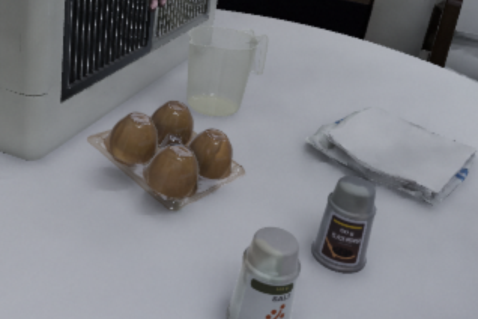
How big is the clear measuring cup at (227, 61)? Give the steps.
Actual size ≈ 11.1 cm
Edge pixels: (226, 117), (228, 28)
Size in pixels = √((228 - 226)² + (117 - 28)²) = 89 px
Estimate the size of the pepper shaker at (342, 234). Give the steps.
Actual size ≈ 7.6 cm
Edge pixels: (335, 272), (354, 176)
Size in pixels = √((354 - 335)² + (272 - 176)²) = 98 px
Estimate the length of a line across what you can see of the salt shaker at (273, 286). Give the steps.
Actual size ≈ 3.9 cm
Edge pixels: (236, 281), (295, 290)
Size in pixels = √((295 - 236)² + (290 - 281)²) = 60 px
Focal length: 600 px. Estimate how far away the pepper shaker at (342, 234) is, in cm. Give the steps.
Distance from the camera = focal length × actual size / size in pixels = 600 × 7.6 / 98 = 46.5 cm
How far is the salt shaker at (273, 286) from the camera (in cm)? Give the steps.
Distance from the camera = focal length × actual size / size in pixels = 600 × 3.9 / 60 = 39.0 cm
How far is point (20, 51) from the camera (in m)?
0.51
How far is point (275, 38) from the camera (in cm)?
103.3
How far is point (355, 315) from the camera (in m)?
0.42
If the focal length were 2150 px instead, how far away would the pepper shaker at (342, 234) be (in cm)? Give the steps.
Distance from the camera = focal length × actual size / size in pixels = 2150 × 7.6 / 98 = 166.7 cm
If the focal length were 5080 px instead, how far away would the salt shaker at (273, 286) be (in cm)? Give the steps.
Distance from the camera = focal length × actual size / size in pixels = 5080 × 3.9 / 60 = 330.2 cm
